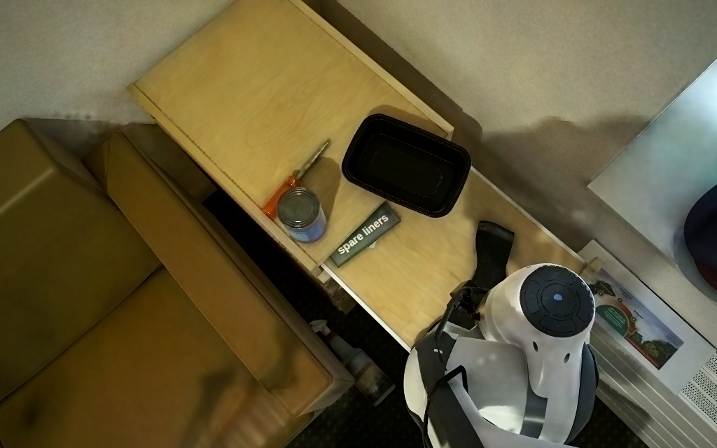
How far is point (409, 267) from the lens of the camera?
1035 mm

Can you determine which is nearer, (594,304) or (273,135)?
(594,304)

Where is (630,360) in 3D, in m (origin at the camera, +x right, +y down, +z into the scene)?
(0.541, 0.271, 1.084)

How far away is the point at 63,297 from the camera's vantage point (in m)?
1.174

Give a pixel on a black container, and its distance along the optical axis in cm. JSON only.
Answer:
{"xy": [440, 166], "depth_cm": 104.8}

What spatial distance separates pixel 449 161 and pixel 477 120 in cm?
17.5

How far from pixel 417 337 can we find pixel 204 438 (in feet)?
1.814

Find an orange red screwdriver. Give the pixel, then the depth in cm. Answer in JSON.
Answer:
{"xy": [267, 208], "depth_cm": 101.4}

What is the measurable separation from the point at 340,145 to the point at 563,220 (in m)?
0.511

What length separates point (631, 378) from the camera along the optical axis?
1.150m

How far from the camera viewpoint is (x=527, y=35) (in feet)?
2.749

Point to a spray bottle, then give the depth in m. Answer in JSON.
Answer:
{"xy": [362, 363], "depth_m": 1.591}

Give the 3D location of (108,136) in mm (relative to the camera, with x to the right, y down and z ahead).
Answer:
(-526, -184, 1151)

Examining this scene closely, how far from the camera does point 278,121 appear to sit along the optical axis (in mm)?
1092

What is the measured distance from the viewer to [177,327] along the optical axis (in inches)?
50.18

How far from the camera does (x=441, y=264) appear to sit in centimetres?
103.4

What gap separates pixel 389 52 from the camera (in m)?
1.270

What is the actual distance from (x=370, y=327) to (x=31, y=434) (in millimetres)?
917

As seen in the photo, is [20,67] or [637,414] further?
[637,414]

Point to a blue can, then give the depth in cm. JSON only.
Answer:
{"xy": [318, 229], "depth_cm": 96.6}

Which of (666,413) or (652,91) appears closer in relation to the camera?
(652,91)
